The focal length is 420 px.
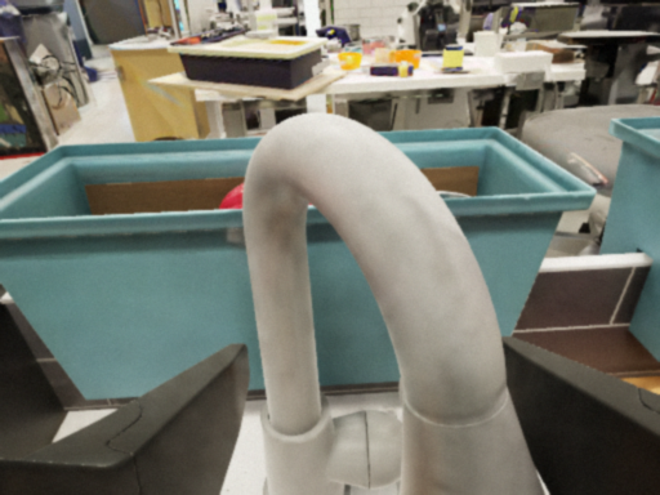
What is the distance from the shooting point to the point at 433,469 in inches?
2.96

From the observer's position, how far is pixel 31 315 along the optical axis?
0.639ft

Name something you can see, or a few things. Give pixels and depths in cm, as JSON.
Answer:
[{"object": "grey faucet spout", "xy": [417, 282], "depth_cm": 6.8}]

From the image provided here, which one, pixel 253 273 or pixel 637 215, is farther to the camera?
pixel 637 215

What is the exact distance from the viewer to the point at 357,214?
0.07 meters

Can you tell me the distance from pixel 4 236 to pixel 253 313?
4.10 inches

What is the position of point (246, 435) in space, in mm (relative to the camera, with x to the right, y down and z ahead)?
(-53, 120, 268)

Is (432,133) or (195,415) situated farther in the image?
(432,133)

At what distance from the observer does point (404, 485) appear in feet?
0.28

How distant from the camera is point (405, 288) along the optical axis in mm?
69

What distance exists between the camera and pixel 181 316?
20.0 centimetres

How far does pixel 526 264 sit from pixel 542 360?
0.12 meters

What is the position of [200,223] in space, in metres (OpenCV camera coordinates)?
(-0.051, -0.009, 0.164)

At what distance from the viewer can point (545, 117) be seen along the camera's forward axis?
113.6 cm

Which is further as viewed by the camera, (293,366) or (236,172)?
(236,172)

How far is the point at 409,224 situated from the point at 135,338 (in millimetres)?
182

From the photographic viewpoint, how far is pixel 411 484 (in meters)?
0.08

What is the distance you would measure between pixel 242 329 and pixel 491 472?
0.500 feet
